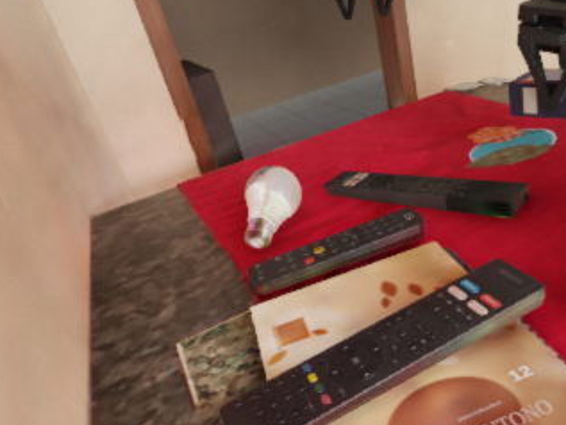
What's the depth of the magazine at (486, 397) in this frame?
Roughly 0.260 m.
How far into the scene is the short black remote at (290, 265), counting from the camera?
Roughly 0.446 m.
Could you estimate how far the spot at pixel (202, 263) is from the camera?
Roughly 0.535 m.
